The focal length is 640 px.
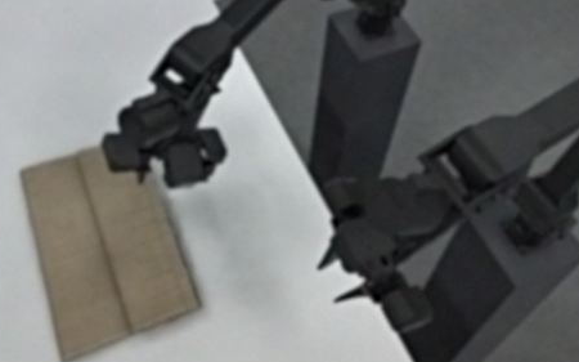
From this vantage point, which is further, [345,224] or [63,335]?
[63,335]

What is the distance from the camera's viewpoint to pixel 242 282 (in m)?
0.973

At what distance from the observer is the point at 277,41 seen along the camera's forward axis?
7.577 feet

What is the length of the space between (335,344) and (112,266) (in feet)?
1.139

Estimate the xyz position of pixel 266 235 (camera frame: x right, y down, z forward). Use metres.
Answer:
(-0.037, 0.084, 1.017)

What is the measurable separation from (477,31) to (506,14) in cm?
15.5

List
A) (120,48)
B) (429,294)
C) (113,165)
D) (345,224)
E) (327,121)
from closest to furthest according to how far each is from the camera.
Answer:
(345,224) < (113,165) < (120,48) < (429,294) < (327,121)

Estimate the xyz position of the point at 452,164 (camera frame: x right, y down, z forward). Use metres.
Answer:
(0.169, -0.019, 0.670)

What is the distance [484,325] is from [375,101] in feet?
1.653

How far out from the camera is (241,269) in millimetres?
984

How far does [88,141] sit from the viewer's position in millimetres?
1093

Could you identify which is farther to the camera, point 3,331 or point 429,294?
point 429,294

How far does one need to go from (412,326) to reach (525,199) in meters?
0.326

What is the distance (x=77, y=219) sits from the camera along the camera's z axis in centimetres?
100.2

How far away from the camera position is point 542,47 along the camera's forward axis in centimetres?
234.8

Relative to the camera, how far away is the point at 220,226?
1021 millimetres

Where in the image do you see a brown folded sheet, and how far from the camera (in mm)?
(117, 232), 981 mm

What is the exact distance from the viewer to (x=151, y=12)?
1266 mm
